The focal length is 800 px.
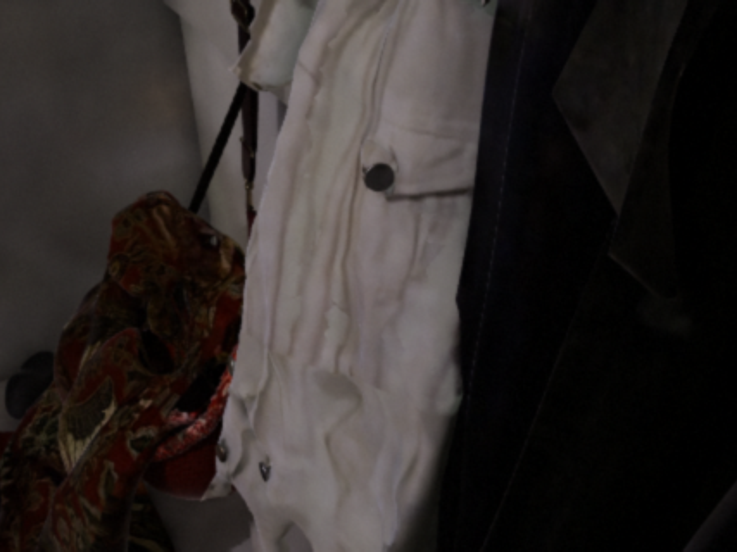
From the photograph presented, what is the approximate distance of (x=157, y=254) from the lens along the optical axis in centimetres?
80.6

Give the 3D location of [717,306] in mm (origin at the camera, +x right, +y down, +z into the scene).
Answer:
(126, 11, 289)

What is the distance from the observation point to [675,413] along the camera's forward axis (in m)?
0.309

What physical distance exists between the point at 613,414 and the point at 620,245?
10.3cm

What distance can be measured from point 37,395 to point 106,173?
12.38 inches

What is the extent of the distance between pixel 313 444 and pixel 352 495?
0.165 feet

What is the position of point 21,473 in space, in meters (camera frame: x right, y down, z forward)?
(-0.431, 0.246, 0.998)

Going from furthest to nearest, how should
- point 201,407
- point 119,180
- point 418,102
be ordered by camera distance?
point 119,180
point 201,407
point 418,102

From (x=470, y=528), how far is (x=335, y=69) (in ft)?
1.040

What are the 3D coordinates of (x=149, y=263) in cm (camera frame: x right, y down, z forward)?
(-21.9, -1.3, 80.2)

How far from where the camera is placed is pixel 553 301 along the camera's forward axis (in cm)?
40.5

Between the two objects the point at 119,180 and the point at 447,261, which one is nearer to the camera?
the point at 447,261

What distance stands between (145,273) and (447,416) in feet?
1.325

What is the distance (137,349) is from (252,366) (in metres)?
0.203

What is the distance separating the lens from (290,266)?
514mm

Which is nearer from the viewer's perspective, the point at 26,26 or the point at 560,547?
the point at 560,547

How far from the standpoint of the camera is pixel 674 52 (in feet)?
0.833

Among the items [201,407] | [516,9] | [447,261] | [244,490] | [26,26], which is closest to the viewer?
[516,9]

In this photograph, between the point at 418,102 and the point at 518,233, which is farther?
the point at 418,102

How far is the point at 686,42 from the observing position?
0.253 metres

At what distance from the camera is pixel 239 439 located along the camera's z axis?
679 mm

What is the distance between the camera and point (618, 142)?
1.022 feet

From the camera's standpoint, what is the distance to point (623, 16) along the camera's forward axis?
29.9cm
